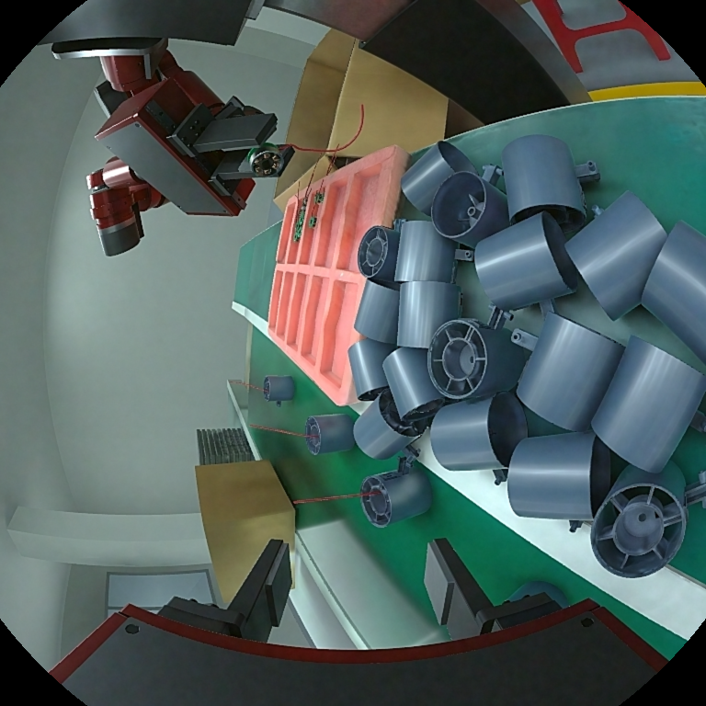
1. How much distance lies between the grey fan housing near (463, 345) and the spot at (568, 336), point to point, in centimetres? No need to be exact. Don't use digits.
Nine centimetres.
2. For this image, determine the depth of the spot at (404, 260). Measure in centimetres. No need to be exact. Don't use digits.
Twenty-four centimetres.
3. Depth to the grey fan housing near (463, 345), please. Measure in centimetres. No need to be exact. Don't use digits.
Twenty-one centimetres.
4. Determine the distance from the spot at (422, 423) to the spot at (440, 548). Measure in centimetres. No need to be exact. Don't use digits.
Sixteen centimetres.
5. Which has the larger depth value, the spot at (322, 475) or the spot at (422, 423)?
The spot at (322, 475).
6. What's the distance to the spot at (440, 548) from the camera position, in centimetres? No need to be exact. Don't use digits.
Twelve centimetres.
